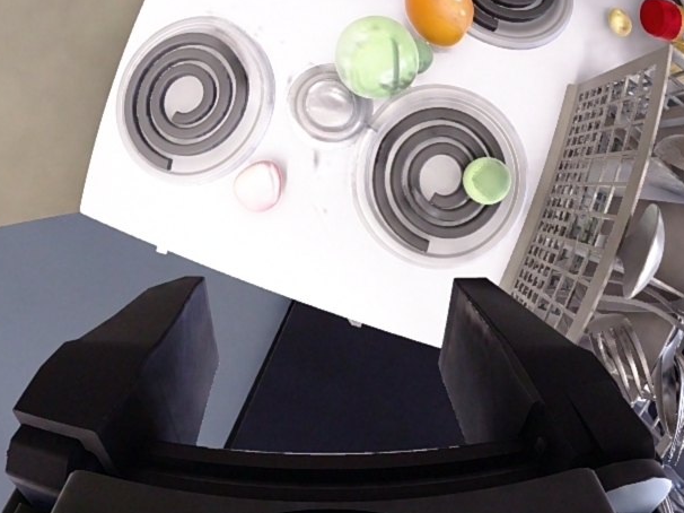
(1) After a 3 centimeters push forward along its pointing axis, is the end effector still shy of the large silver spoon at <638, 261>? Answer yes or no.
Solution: Yes
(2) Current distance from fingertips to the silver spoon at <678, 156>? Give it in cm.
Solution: 16.2 centimeters
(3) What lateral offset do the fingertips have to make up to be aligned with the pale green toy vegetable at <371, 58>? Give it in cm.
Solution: 2.4 centimeters right
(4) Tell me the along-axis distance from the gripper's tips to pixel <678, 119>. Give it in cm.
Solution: 12.2 centimeters
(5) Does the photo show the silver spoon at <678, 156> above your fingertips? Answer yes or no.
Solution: Yes
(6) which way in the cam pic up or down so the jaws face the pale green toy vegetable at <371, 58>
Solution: Up
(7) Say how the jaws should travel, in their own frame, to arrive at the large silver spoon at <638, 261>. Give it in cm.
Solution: 13.9 centimeters right, 1.2 centimeters down, 5.3 centimeters forward
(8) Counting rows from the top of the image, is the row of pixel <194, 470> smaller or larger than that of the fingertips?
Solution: Larger
